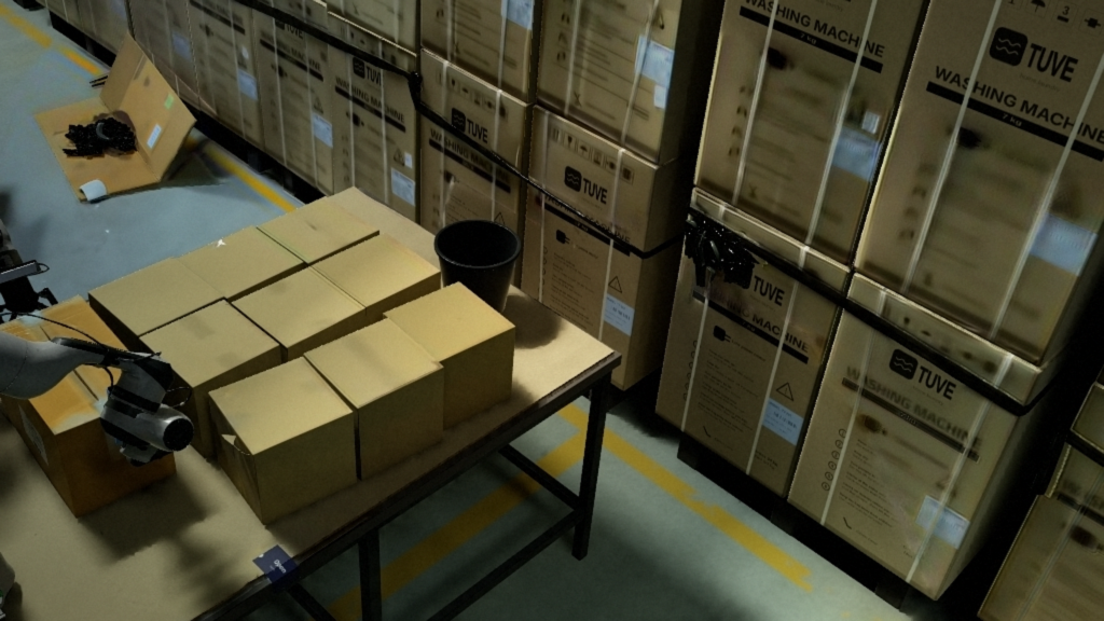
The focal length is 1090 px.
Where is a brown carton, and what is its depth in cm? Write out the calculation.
Pixel: (281, 432)
Edges: (256, 374), (315, 502)
Size in pixels = sqrt((315 - 256)^2 + (502 - 374)^2) = 141 px
Physical size ≈ 35.2 cm
Distance = focal length * physical size / size in pixels = 1090 * 35.2 / 141 = 272.1 cm
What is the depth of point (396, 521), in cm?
388.7
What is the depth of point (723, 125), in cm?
334.7
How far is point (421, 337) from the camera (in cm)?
287.2
